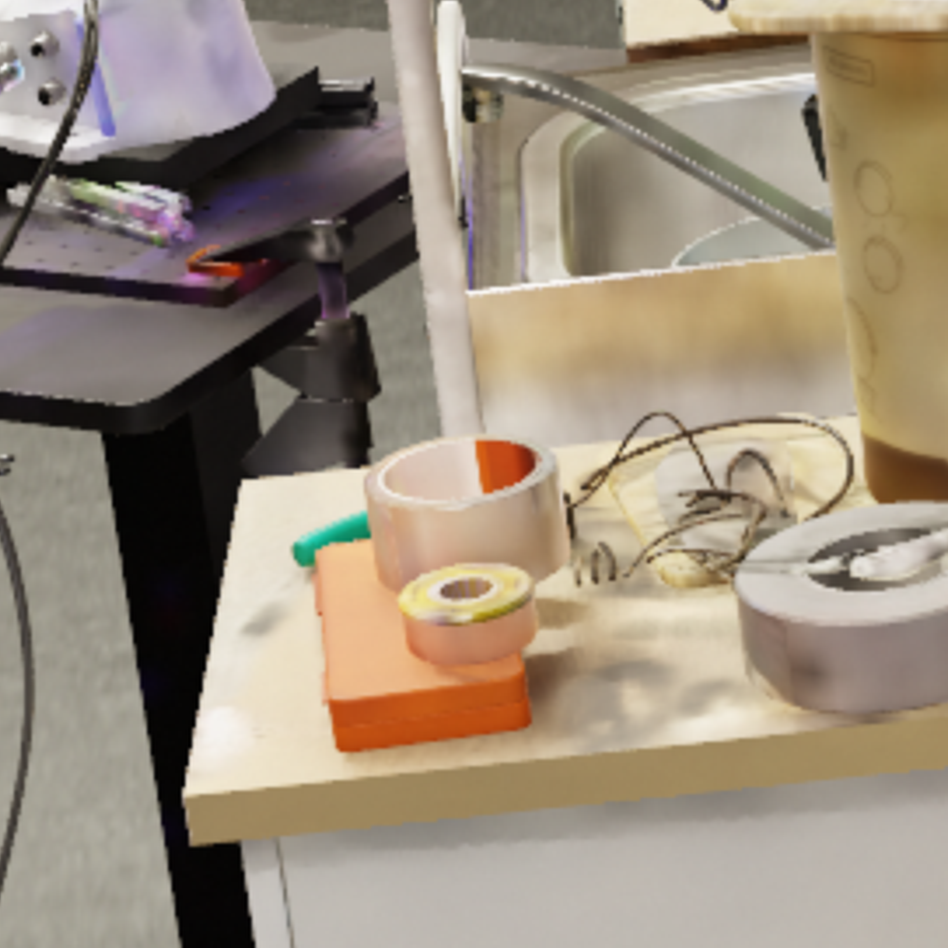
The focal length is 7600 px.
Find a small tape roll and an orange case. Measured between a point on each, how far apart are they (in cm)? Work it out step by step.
Small tape roll: at (498, 599), depth ≈ 358.6 cm
Orange case: at (386, 704), depth ≈ 356.5 cm
Gap in the image plane ≈ 7.1 cm
Depth gap = 358.6 − 356.5 = 2.1 cm
Straight-line distance = √(gap in the image plane² + depth gap²) = √(7.1² + 2.1²) = 7.4 cm
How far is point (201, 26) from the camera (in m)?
4.53
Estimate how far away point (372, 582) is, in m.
3.69
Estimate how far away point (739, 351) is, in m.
3.98
